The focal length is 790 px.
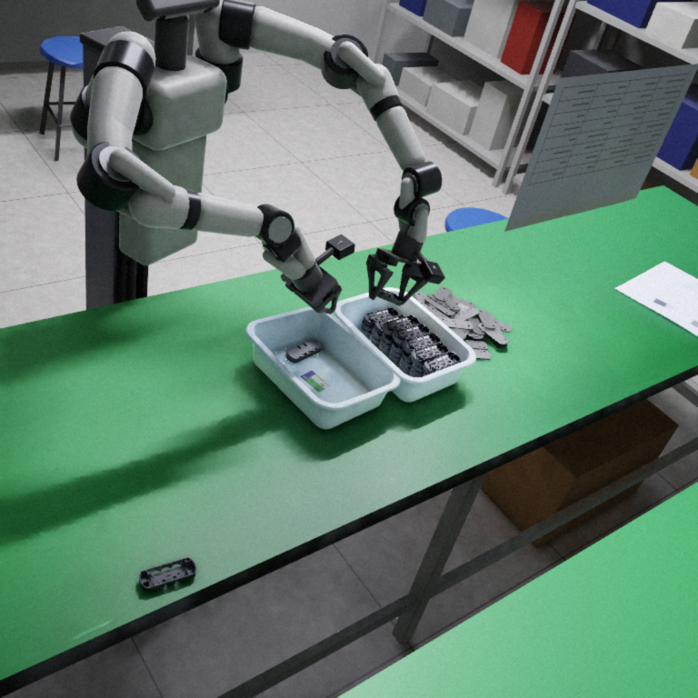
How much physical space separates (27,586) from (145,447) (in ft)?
1.042

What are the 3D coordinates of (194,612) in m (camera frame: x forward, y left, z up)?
(1.987, 0.388, -0.663)

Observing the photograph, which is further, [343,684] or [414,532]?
[414,532]

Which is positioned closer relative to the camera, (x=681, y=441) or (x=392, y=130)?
(x=392, y=130)

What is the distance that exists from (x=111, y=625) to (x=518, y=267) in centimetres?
142.7

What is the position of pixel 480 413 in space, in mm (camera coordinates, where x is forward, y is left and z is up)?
(1633, -272, -135)

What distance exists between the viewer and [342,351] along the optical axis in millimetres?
1651

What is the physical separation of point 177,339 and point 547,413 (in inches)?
31.22

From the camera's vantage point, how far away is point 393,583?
2.170 m

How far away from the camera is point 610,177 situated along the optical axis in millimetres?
1149

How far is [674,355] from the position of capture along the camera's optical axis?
194.9 centimetres

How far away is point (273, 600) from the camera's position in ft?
6.748

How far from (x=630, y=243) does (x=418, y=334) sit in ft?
3.374

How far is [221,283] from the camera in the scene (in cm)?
180.9

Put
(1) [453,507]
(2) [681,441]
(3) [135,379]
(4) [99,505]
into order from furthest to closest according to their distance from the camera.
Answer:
1. (2) [681,441]
2. (1) [453,507]
3. (3) [135,379]
4. (4) [99,505]

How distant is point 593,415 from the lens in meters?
1.727

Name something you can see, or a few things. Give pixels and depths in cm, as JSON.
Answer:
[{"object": "plastic bin", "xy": [334, 372], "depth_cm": 164.2}, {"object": "black lock housing", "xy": [188, 572], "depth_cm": 120.7}, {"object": "white paper sheet", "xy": [673, 290], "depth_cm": 220.3}]

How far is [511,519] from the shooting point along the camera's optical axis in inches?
95.53
